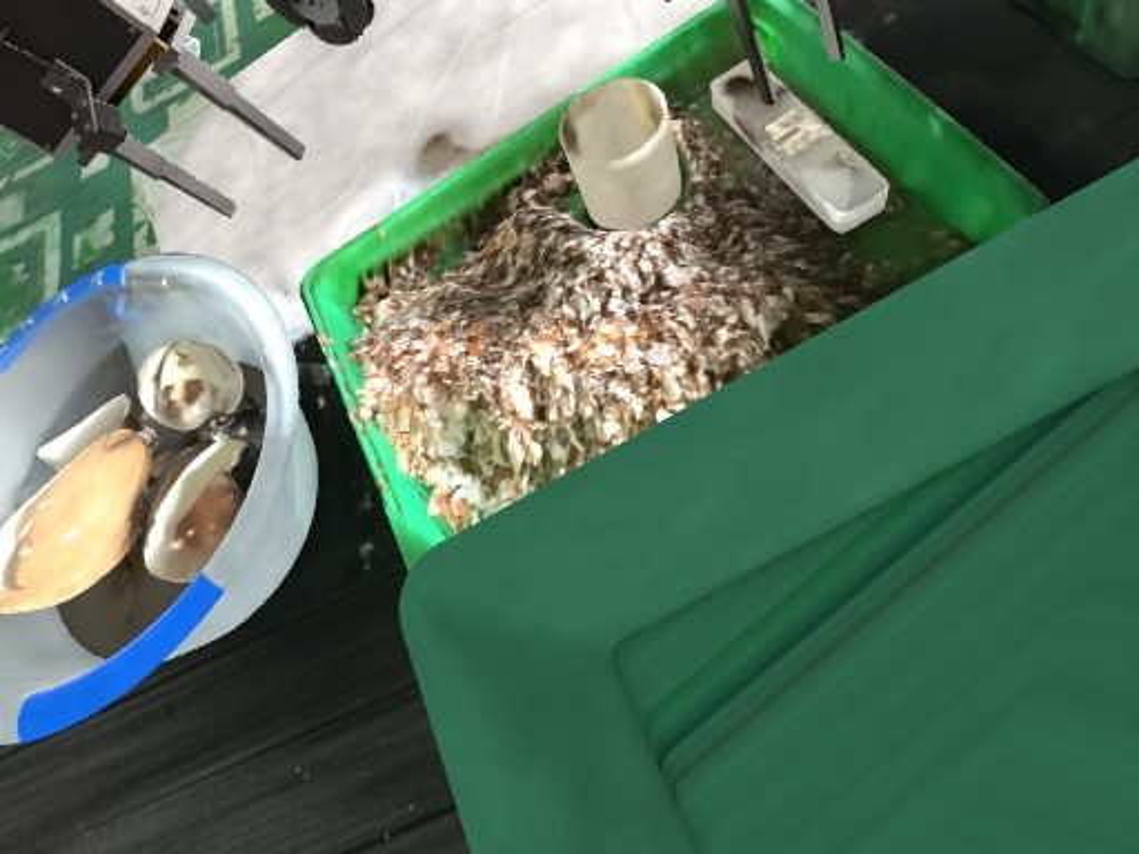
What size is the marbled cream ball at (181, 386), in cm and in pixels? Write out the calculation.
True size ≈ 7.2 cm
Edges: (181, 340), (181, 420)
Size in the image = 420 − 340 = 80 px
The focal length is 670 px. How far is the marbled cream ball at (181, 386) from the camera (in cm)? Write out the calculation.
Distance = focal length × true size / size in the image = 670 × 7.2 / 80 = 60.3 cm
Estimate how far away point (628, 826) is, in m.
0.379
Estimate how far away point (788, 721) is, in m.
0.448
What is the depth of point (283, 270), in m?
0.750
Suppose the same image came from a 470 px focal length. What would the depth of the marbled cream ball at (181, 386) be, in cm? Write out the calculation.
Distance = focal length × true size / size in the image = 470 × 7.2 / 80 = 42.3 cm
